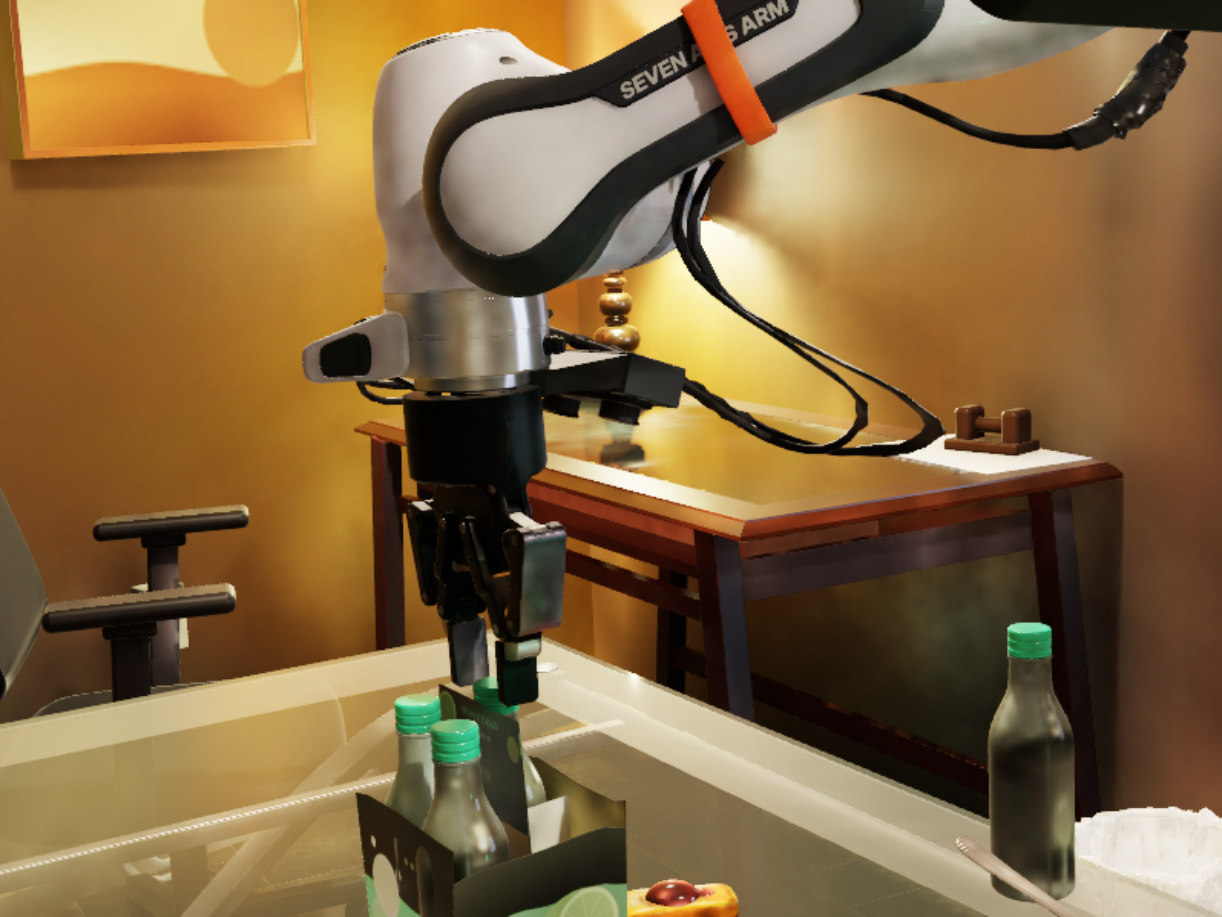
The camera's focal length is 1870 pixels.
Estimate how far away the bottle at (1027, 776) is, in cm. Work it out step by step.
Physical size ≈ 4.9 cm
Edge pixels: (989, 777), (1074, 776)
Size in the image = sqrt((1074 - 989)^2 + (777 - 776)^2) = 85 px
Distance = focal length * physical size / size in the image = 1870 * 4.9 / 85 = 107.8 cm
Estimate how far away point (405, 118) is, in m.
0.965
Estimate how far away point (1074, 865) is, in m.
1.119
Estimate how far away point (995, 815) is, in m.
1.118
